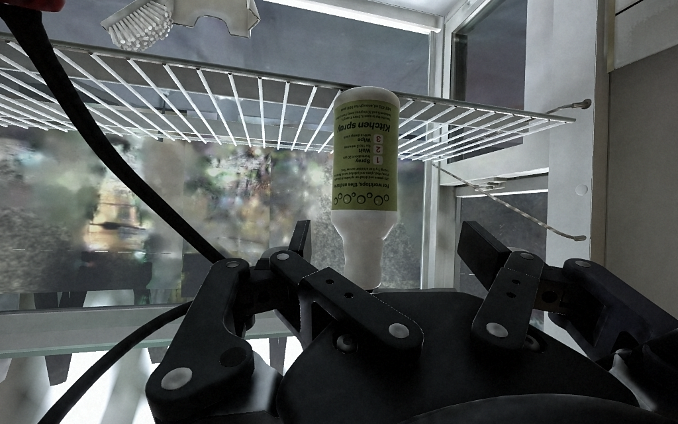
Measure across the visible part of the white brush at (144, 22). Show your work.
Actual size: about 7.4 cm
Opposite edges: (113, 42), (166, 9)
Size in the image = sqrt((166 - 113)^2 + (42 - 9)^2) = 62 px
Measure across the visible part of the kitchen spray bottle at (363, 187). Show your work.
Actual size: about 6.1 cm
Opposite edges: (332, 187), (397, 188)
Size in the image = sqrt((397 - 332)^2 + (188 - 187)^2) = 65 px
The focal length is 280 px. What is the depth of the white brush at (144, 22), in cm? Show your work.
Distance = focal length * actual size / size in the image = 280 * 7.4 / 62 = 33.4 cm
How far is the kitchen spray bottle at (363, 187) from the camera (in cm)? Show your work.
Distance = focal length * actual size / size in the image = 280 * 6.1 / 65 = 26.3 cm
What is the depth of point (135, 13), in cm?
32.5
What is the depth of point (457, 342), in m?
0.07
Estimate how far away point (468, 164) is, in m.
0.52
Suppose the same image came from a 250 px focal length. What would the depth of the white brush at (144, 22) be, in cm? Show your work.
Distance = focal length * actual size / size in the image = 250 * 7.4 / 62 = 29.8 cm
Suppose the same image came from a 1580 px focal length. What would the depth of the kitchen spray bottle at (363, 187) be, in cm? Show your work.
Distance = focal length * actual size / size in the image = 1580 * 6.1 / 65 = 148.3 cm
